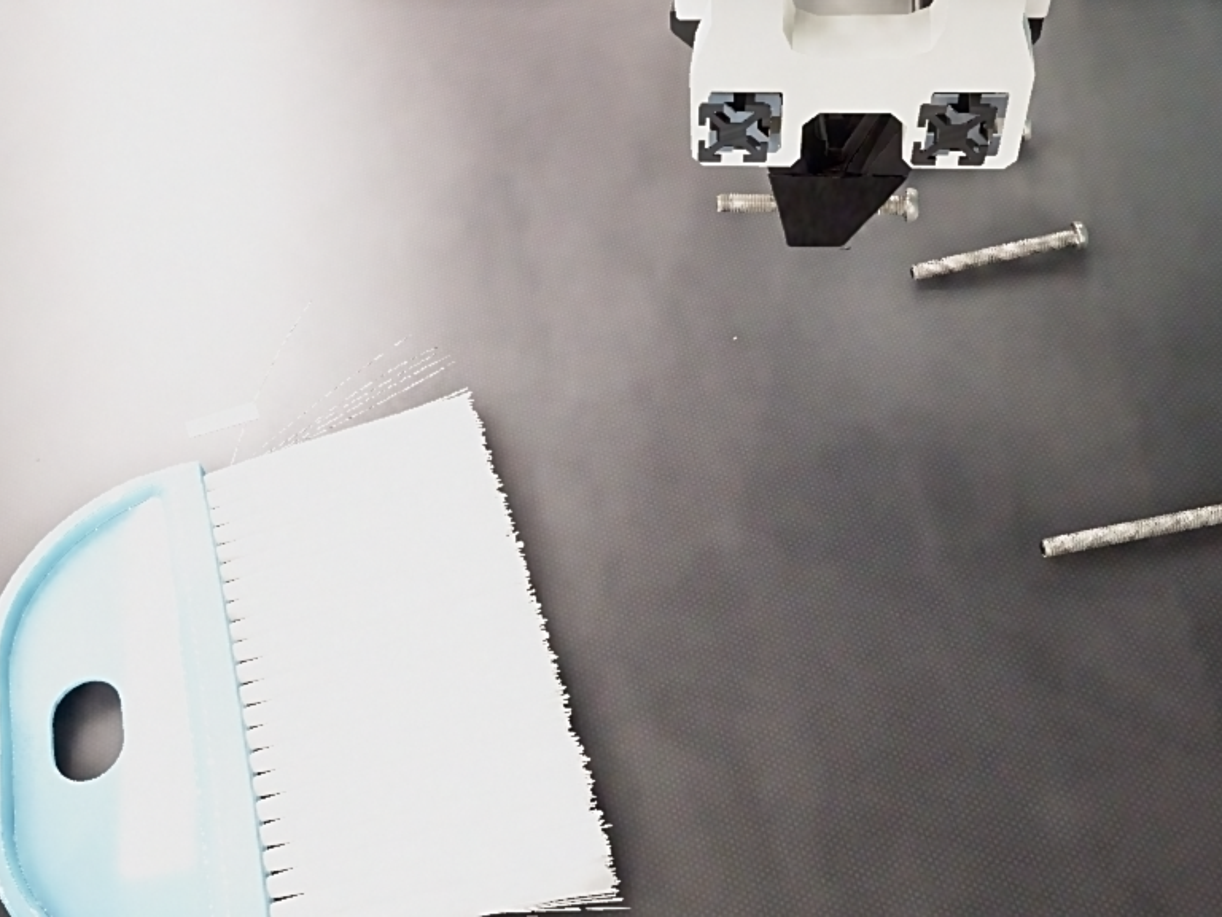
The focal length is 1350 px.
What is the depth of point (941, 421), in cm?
31.0
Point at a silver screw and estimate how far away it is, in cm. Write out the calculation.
Pixel: (1081, 241)
Edge pixels: (916, 279), (1088, 233)
Size in pixels = √((1088 − 916)² + (279 − 233)²) = 178 px
Real size ≈ 4.1 cm
Distance from the camera = focal length × real size ÷ size in pixels = 1350 × 4.1 ÷ 178 = 31.1 cm
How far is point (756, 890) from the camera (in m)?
0.254
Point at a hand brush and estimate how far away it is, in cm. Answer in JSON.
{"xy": [433, 819], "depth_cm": 26.4}
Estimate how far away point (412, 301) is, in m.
0.356
